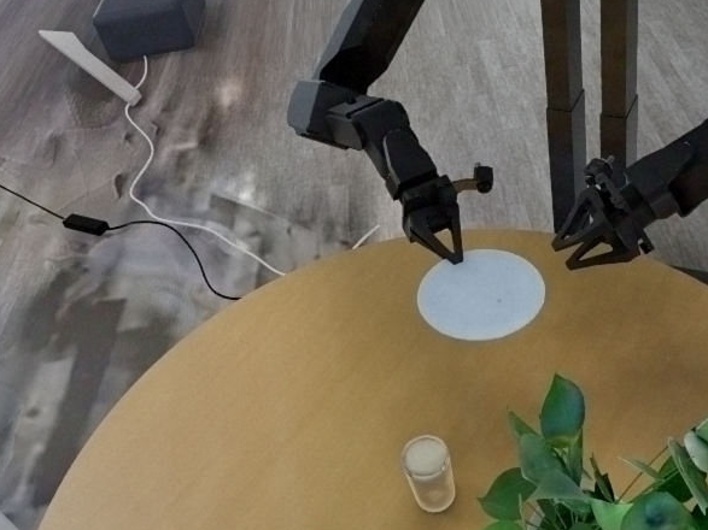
Depth reading at the white dish seen at (469, 299)?
A) 1728 mm
B) 990 mm
C) 567 mm
=> B)
Can you tell if the spot at (701, 376) is closer to the camera than the spot at (575, 230)?
A) No
B) Yes
=> B)
Straight-line distance, the white dish seen at (469, 299) to the spot at (347, 380)?
A) 161 mm
B) 243 mm
=> B)
Okay, the spot at (609, 270) versus the spot at (530, 270): which one's closer to the camera?
A) the spot at (609, 270)
B) the spot at (530, 270)
=> B)
How far is the spot at (347, 380) from where the picture was taken?
A) 524 mm
B) 1138 mm
=> B)
Checking: how far is the spot at (98, 512) from my camera right now?
A) 1862 mm
B) 616 mm
C) 3237 mm
D) 1071 mm
=> D)
Find the depth of the spot at (566, 48).
A) 1237 mm
B) 4316 mm
C) 2310 mm
=> A)
